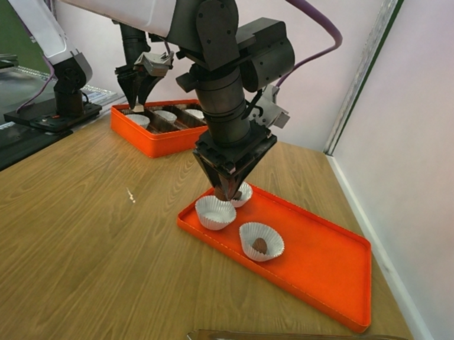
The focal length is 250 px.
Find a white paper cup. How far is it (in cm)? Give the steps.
Position in the image: (246, 234)
Opposite edges: (241, 245), (280, 235)
Size in pixels = sqrt((280 - 241)^2 + (245 - 235)^2) = 40 px
True size: about 6.8 cm
Depth = focal length * true size / size in pixels = 250 * 6.8 / 40 = 42.5 cm
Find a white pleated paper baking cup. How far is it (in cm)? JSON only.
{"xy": [209, 208], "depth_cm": 48.1}
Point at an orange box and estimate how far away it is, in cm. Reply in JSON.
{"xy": [126, 131], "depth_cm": 64.5}
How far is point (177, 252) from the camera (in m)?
0.389
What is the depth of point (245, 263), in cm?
39.0
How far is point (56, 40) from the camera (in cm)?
56.4
